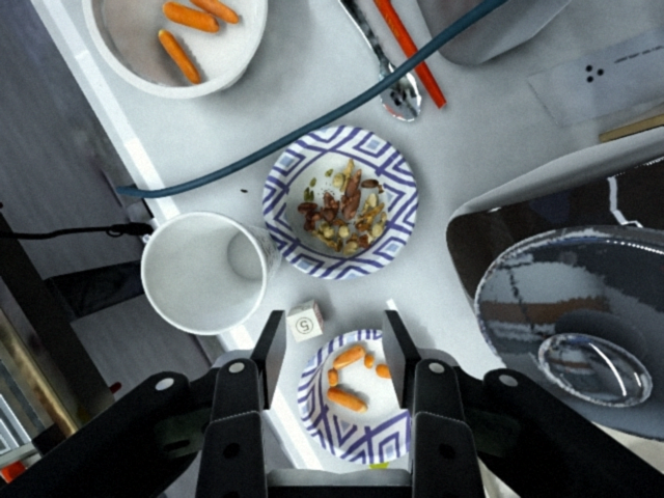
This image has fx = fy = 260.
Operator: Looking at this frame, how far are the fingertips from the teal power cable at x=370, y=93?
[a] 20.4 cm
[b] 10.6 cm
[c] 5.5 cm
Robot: a
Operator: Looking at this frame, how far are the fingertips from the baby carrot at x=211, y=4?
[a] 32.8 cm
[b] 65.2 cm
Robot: a
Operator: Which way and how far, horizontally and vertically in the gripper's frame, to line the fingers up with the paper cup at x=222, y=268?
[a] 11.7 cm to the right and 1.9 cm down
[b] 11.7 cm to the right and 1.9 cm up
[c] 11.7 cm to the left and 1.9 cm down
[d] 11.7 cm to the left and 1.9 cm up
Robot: c
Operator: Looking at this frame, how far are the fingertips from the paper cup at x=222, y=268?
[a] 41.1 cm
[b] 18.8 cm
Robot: b
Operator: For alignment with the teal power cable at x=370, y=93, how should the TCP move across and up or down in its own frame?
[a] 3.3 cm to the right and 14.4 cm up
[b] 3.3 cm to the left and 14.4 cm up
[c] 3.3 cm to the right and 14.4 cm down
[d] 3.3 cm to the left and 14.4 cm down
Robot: a
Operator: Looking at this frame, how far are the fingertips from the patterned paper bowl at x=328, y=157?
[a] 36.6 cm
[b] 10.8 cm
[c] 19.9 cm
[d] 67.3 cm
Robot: c
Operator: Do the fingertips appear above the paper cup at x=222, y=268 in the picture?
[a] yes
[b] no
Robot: b
